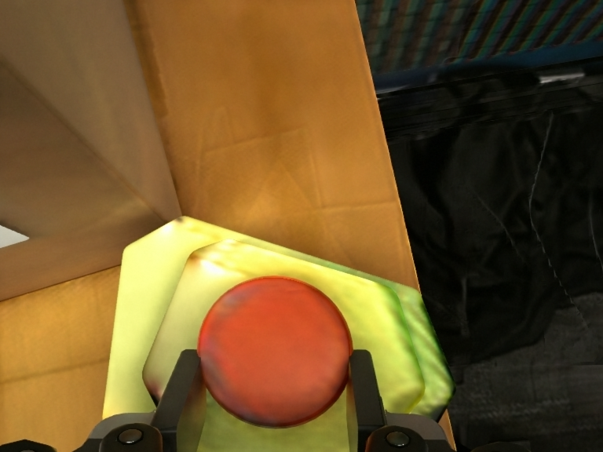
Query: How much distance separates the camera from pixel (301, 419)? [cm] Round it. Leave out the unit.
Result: 15
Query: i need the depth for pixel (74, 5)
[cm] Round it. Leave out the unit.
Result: 16
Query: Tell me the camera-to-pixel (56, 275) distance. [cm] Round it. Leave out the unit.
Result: 25
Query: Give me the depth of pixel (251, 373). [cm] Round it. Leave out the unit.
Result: 15
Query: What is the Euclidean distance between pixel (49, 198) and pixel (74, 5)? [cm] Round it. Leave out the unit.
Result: 6
